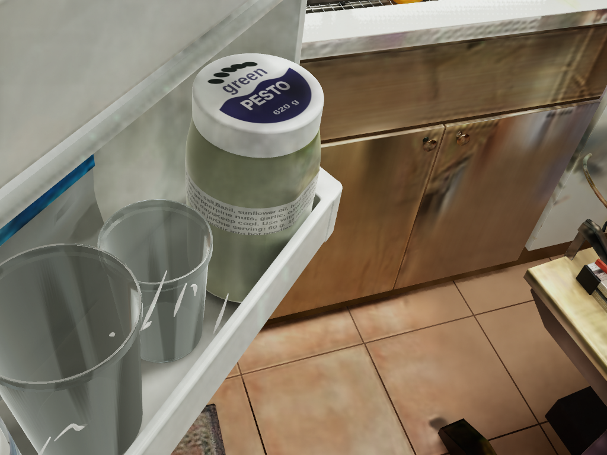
[request] Please tell me the depth of the cupboard door seen at (464, 215) as seen from the camera. In m, please. Digits only.
[reply] 1.70
[request] Estimate the camera's range to the spot at (55, 44). In m, please. Digits only.
[reply] 0.15
[request] The spot at (422, 304) is how far from the camera? In m, please. Digits only.
[reply] 1.92
[request] Checking: how far is the cupboard door seen at (464, 215) from the spot at (581, 87)? In m, please. Digits only.
[reply] 0.42
[request] Could you estimate how far the spot at (581, 87) is from the camera? In m, please. Digits only.
[reply] 1.49
[request] Find the depth of the spot at (416, 189). In m, please. Digits only.
[reply] 1.55
[request] Tell me the distance between the camera and the spot at (419, 287). In m, please. Digits only.
[reply] 1.95
[request] Is the separation between the spot at (387, 149) and the camera under 1.1 m?
[reply] no
